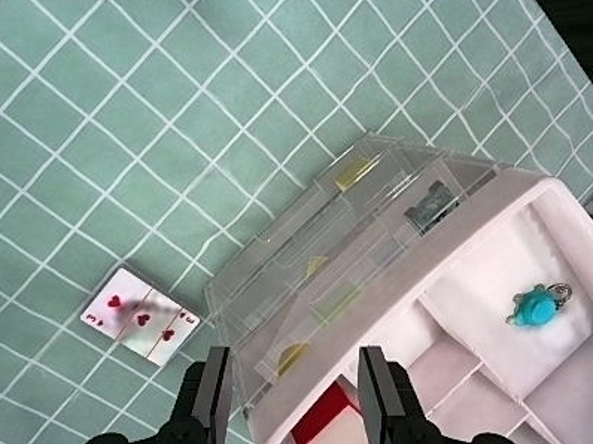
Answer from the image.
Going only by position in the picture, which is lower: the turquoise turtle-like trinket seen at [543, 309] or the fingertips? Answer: The fingertips
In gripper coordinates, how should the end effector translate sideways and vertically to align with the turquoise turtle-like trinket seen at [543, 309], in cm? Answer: 15.2 cm right and 4.0 cm down
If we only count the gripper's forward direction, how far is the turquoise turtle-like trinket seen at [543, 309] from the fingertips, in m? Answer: 0.119 m
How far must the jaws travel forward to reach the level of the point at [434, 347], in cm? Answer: 10.7 cm
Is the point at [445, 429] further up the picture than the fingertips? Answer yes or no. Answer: No
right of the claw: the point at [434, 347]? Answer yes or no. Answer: Yes
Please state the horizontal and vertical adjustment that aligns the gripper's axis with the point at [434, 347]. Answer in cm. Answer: 8.5 cm right and 5.9 cm down
